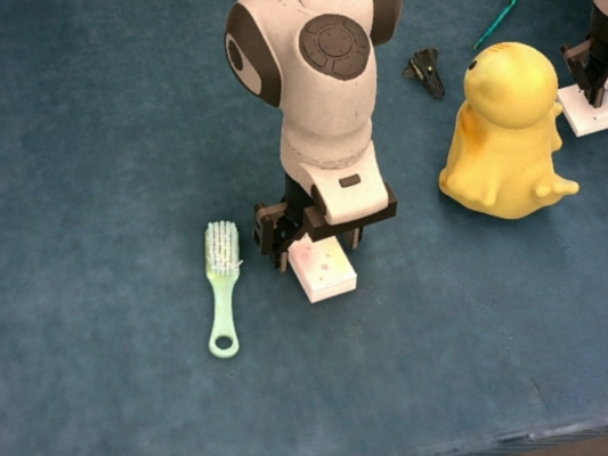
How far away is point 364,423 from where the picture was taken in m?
2.777

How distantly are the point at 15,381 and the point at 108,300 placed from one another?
13.7cm

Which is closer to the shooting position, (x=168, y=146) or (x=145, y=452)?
(x=145, y=452)

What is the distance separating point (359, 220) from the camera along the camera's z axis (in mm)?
2725

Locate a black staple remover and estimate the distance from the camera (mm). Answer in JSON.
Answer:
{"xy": [428, 80], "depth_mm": 3027}

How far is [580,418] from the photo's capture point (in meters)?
2.794

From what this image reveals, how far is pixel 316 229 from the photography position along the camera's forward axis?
2.705 meters

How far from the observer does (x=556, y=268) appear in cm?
290.6

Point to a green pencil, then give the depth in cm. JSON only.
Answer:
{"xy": [501, 17], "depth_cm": 310.5}

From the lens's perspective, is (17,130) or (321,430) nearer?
(321,430)

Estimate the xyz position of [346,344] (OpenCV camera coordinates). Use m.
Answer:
(0.043, 0.120, 2.833)

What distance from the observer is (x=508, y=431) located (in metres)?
2.780

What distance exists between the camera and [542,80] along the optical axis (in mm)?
2813

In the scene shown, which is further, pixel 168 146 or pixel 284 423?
pixel 168 146

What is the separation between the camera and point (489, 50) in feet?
9.322

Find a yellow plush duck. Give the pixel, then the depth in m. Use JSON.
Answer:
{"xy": [505, 146], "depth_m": 2.852}

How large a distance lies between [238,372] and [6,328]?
0.242 meters

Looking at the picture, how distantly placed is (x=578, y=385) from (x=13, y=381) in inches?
22.61

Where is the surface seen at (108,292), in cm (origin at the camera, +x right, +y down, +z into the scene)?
(-20.2, 6.7, 285.7)

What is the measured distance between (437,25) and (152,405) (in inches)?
23.65

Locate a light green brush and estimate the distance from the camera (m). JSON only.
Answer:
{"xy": [227, 268], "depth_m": 2.861}
